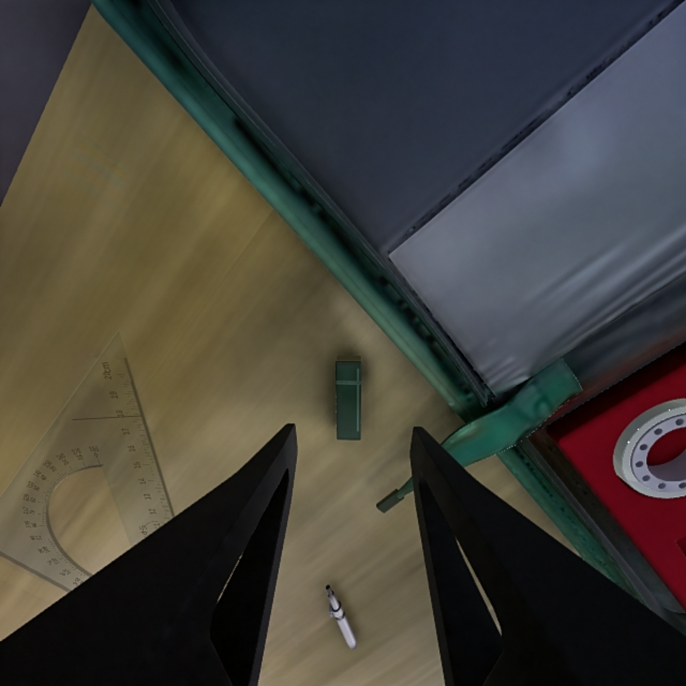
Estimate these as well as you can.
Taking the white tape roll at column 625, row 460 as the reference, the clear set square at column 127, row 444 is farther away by 0.028 meters.
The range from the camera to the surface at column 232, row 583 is 0.078 meters.
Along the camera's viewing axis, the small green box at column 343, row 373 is 0.128 meters out.
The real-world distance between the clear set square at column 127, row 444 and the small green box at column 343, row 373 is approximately 0.118 meters.
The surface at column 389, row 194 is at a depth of 0.090 meters.
